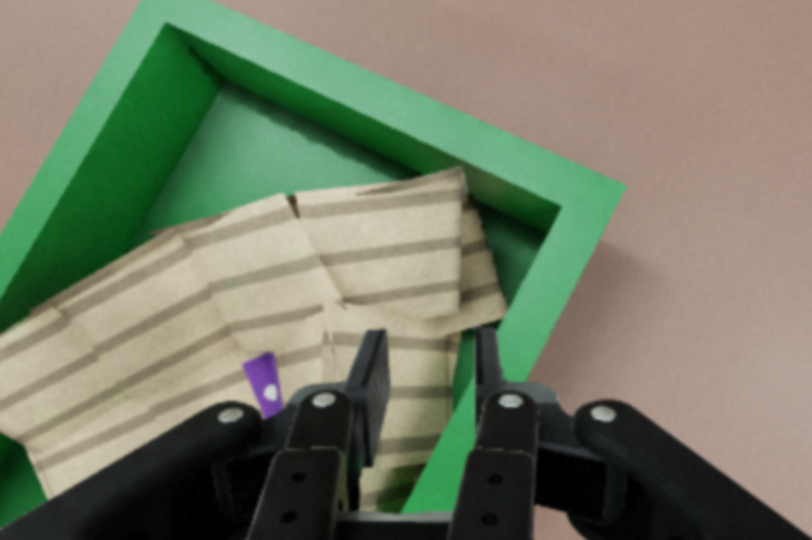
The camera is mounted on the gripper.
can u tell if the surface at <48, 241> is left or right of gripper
Confirmed: left.
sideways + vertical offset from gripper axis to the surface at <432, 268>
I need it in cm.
You'd move 0.8 cm to the left and 1.5 cm down.
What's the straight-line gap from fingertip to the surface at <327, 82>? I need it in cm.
The surface at <327, 82> is 18.9 cm away.
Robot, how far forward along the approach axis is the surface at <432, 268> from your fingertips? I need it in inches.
Roughly 5.0 in.
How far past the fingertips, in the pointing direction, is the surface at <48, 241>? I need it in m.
It's 0.145 m.
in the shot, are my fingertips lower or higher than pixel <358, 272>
The fingertips are lower in the shot.
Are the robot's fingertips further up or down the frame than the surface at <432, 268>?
The robot's fingertips are further down in the frame.
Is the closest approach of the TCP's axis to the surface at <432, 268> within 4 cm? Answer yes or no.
Yes
